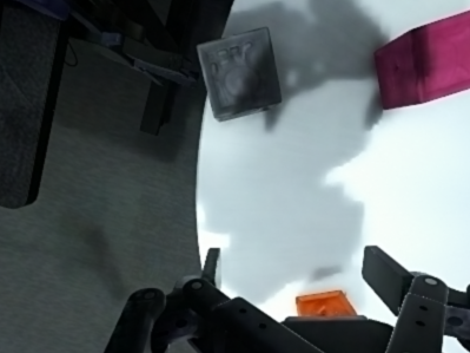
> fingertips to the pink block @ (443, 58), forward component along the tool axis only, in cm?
6.0 cm
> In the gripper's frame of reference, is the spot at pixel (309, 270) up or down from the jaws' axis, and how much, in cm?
down: 7.7 cm
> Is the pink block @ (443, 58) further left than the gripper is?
no
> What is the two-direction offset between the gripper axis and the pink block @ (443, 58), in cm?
right: 12.3 cm / up: 12.8 cm
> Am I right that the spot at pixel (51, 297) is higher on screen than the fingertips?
no
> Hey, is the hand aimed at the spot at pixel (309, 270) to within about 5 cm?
no
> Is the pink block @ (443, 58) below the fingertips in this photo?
no
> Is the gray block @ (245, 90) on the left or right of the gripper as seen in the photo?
left
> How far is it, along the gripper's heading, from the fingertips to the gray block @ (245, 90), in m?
0.059 m
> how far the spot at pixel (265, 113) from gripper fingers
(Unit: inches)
5.7 in
